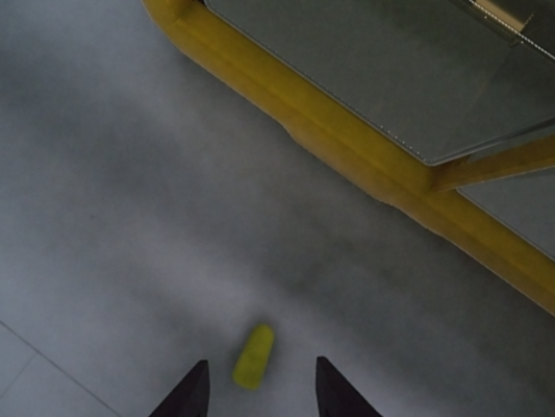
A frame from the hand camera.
Say the depth of the spot at pixel (94, 174). Answer in a sentence. The range from the camera to the spot at pixel (94, 174) is 12.7 centimetres.
Say the depth of the spot at pixel (95, 22). Answer in a sentence. The range from the camera to the spot at pixel (95, 22) is 13.3 centimetres.
Say the depth of the spot at pixel (40, 156). Answer in a sentence. The range from the camera to the spot at pixel (40, 156) is 12.7 centimetres.
